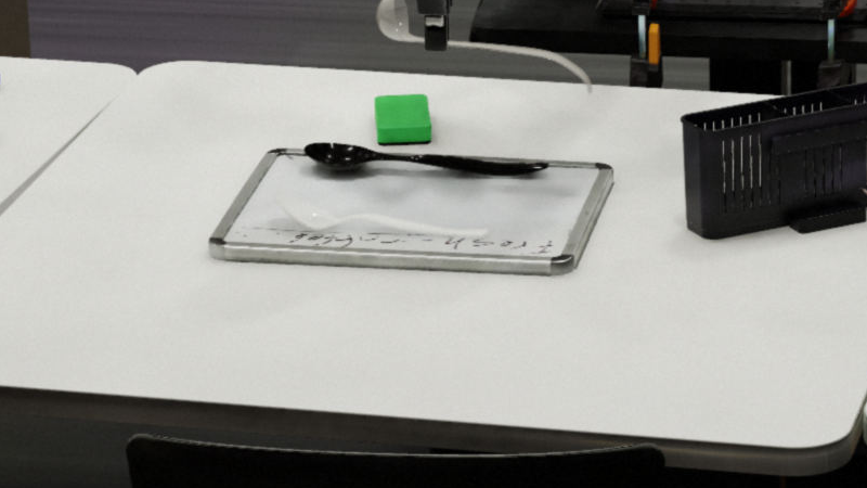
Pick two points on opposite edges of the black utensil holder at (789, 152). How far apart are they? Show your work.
Actual size ~ 14.1 cm
Edges: (798, 93), (823, 229)
Size in pixels = sqrt((823 - 798)**2 + (229 - 93)**2) = 138 px
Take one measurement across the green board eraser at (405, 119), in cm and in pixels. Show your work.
Actual size ~ 5.6 cm
Edges: (376, 121), (430, 118)
Size in pixels = sqrt((430 - 376)**2 + (121 - 118)**2) = 54 px
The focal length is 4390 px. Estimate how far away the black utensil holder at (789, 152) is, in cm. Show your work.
Depth = focal length * actual size / size in pixels = 4390 * 14.1 / 138 = 448.5 cm
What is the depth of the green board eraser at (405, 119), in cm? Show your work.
Depth = focal length * actual size / size in pixels = 4390 * 5.6 / 54 = 455.3 cm
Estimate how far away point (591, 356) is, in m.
3.986
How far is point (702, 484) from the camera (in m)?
5.285
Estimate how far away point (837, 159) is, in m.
4.284
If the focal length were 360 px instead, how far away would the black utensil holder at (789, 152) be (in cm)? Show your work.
Depth = focal length * actual size / size in pixels = 360 * 14.1 / 138 = 36.8 cm
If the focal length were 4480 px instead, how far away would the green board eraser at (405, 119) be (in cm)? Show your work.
Depth = focal length * actual size / size in pixels = 4480 * 5.6 / 54 = 464.6 cm
